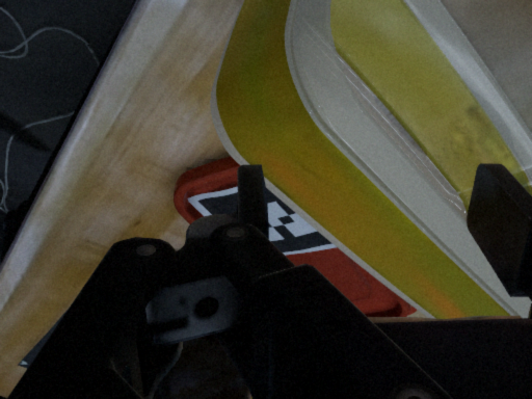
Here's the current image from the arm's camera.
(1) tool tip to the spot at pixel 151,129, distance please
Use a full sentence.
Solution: Right now, the spot at pixel 151,129 is 22.7cm from the gripper tips.
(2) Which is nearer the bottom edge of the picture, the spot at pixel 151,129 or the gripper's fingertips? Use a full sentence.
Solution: The gripper's fingertips are closer to the bottom edge than the spot at pixel 151,129.
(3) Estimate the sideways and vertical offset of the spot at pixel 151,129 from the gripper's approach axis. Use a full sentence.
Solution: The alignment correction needed for the spot at pixel 151,129 in gripper coordinates is 10.0cm left and 5.2cm down.
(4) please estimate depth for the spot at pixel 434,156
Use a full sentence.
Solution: The camera's distance to the spot at pixel 434,156 comes out to 35.3cm.
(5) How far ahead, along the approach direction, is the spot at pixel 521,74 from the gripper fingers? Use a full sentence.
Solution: The forward distance from the fingertips along the approach axis to the spot at pixel 521,74 is 13.7cm.
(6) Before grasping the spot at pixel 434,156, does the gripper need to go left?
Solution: no
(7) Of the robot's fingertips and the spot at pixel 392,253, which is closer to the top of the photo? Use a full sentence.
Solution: The robot's fingertips are closer to the top edge than the spot at pixel 392,253.
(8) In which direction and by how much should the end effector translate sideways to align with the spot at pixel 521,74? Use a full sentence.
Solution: The lateral offset of the spot at pixel 521,74 from the gripper fingertips is 10.7cm right.
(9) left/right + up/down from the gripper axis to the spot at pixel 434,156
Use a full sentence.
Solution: To center the spot at pixel 434,156 on the tool axis, the gripper moves 7.9cm right and 6.1cm down.
